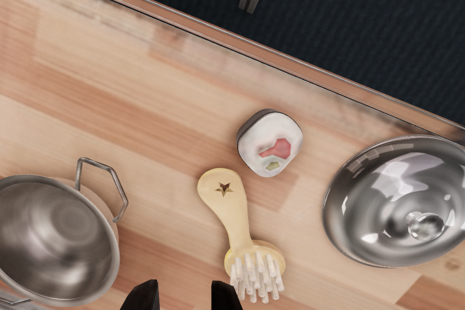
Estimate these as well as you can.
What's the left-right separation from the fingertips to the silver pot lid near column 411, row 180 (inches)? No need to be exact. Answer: Right: 5 inches
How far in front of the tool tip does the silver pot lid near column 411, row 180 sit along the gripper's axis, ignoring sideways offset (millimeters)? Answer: About 27 millimeters
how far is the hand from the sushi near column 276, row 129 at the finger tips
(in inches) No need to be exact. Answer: About 4 inches
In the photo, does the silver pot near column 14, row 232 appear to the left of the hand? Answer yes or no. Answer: Yes
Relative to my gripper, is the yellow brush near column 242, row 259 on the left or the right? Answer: Right
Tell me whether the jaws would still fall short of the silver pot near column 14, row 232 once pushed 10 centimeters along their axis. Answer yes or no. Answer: No
